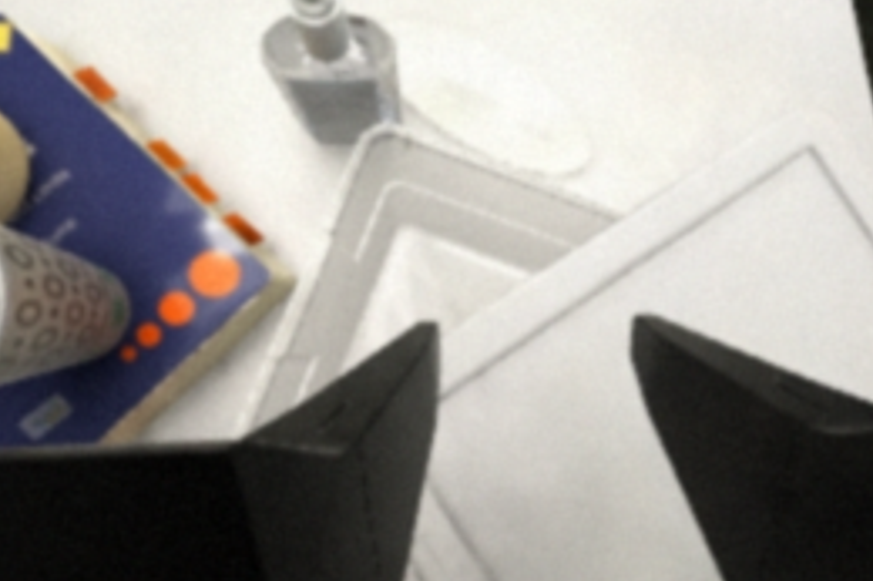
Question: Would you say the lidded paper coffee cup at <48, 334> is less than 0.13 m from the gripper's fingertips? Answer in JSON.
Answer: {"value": false}

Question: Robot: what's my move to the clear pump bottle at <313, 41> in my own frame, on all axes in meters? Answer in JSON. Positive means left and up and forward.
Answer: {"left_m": 0.096, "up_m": 0.072, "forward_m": 0.185}

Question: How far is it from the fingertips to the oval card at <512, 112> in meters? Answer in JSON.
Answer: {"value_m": 0.318}

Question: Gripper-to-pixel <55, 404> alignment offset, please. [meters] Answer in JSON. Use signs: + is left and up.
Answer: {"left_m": 0.258, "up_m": -0.119}

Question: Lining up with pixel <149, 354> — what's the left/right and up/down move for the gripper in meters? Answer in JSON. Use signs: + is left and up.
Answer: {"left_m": 0.210, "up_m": -0.097}

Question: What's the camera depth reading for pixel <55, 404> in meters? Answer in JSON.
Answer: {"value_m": 0.285}

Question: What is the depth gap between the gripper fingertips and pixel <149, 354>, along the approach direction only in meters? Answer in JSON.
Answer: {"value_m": 0.167}

